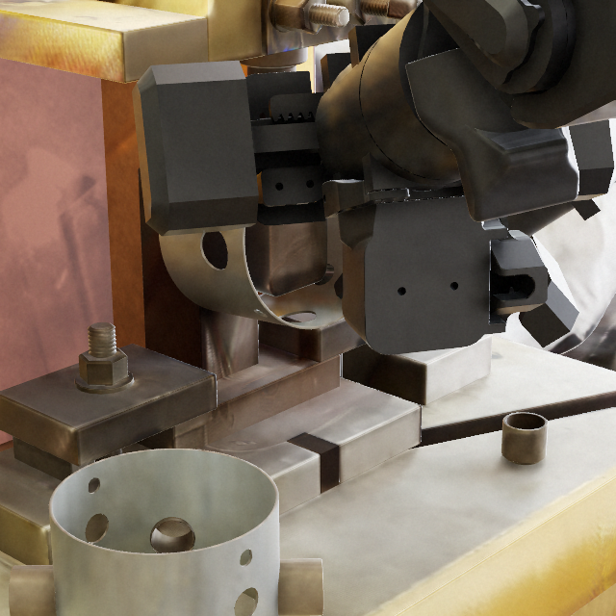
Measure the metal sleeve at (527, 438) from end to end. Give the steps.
True span ≈ 2.6 cm
Endpoints: (501, 437), (546, 439)
Span in the image = sqrt((546 - 501)^2 + (439 - 437)^2) = 45 px
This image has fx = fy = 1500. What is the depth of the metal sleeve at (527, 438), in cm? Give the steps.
Depth = focal length * true span / span in the image = 1500 * 2.6 / 45 = 86.7 cm
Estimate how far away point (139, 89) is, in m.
0.550
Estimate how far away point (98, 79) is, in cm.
141.4
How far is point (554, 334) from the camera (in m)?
0.838
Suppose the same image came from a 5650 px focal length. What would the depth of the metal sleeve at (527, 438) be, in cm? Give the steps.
Depth = focal length * true span / span in the image = 5650 * 2.6 / 45 = 326.4 cm
